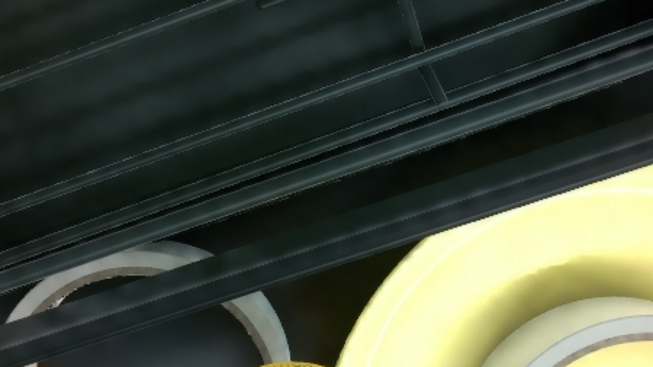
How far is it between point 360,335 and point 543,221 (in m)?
0.07

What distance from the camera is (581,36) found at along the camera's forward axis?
0.17m

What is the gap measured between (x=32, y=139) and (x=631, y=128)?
148 mm

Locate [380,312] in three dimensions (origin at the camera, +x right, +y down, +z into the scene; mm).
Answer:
(16, 40, 175)

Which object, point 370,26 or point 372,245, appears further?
point 370,26

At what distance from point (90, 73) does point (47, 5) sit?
0.02 metres

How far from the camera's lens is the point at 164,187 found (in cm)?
15.8

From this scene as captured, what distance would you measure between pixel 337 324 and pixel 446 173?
5.9 cm

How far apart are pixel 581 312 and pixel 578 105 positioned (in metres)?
0.06

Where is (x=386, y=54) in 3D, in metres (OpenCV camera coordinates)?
(0.016, -0.036, 0.162)

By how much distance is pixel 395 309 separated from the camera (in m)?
0.18

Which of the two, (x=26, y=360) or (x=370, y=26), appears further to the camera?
(x=370, y=26)

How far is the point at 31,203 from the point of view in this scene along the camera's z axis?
0.13 metres

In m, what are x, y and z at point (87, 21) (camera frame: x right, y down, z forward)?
(-0.066, -0.045, 0.152)

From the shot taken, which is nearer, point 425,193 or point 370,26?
point 425,193

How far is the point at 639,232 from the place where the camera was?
7.21 inches

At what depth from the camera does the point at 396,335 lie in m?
0.18

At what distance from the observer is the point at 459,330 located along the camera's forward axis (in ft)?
0.59

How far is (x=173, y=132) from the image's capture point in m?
0.16

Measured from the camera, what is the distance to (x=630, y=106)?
18.4 cm

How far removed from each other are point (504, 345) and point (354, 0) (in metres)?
0.11
